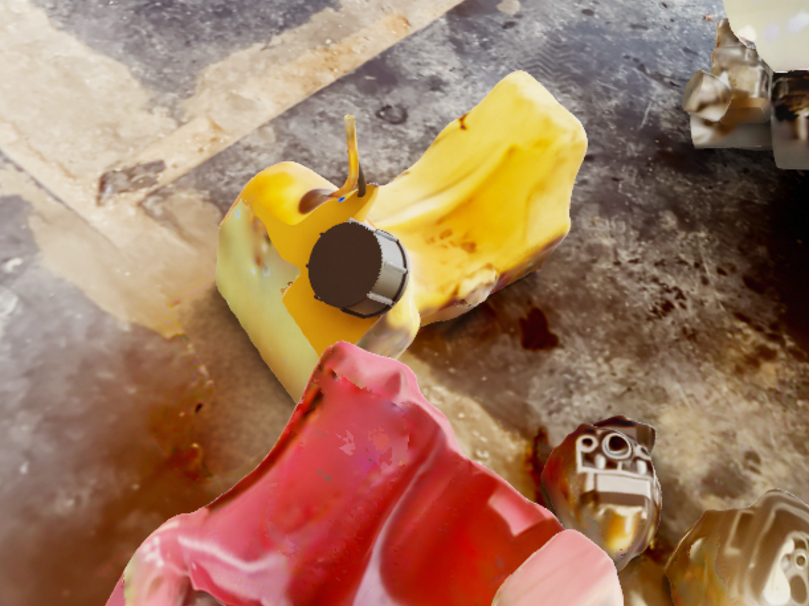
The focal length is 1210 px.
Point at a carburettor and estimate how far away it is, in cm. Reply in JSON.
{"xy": [626, 498], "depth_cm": 64.2}
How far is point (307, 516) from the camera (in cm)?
56.6
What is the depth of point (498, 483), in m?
0.590
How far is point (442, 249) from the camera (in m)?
0.734
